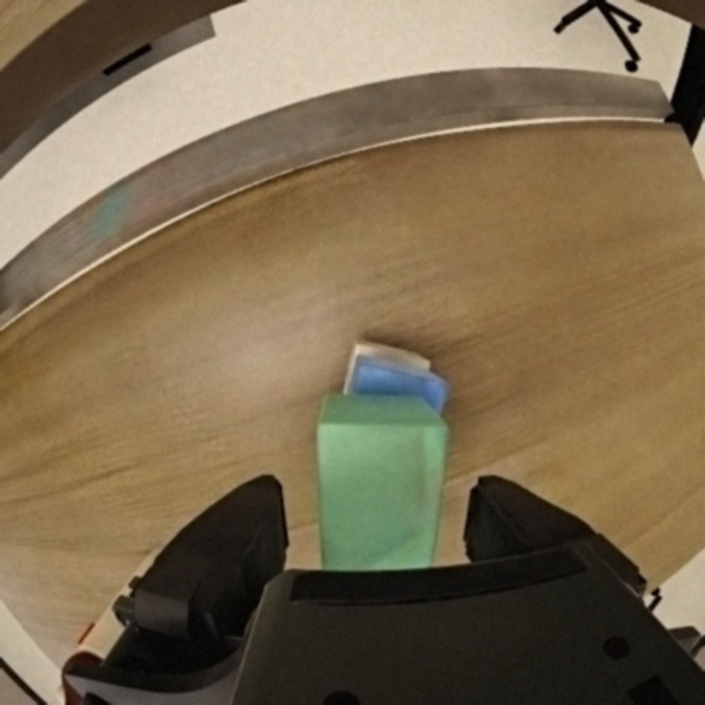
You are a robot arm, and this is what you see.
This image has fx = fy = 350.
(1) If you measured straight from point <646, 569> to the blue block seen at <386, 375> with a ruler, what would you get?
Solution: Approximately 315 mm.
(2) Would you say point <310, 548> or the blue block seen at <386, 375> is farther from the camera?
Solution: Point <310, 548>.
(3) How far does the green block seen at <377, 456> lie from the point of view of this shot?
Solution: Approximately 74 mm.
